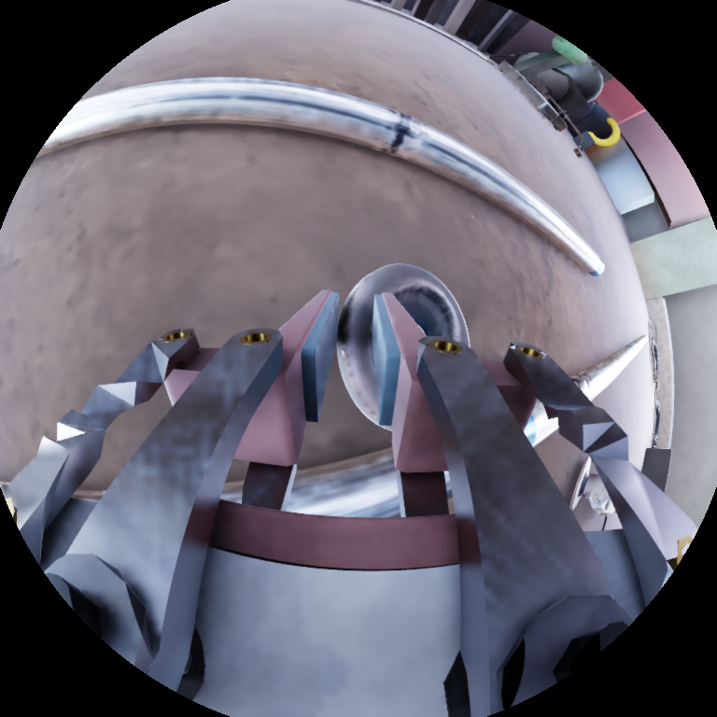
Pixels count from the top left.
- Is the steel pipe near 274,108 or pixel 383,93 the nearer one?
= steel pipe near 274,108
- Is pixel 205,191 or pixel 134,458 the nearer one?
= pixel 134,458
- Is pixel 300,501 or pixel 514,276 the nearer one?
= pixel 300,501
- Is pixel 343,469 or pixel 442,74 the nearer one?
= pixel 343,469
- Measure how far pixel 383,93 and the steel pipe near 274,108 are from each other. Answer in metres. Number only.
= 0.200
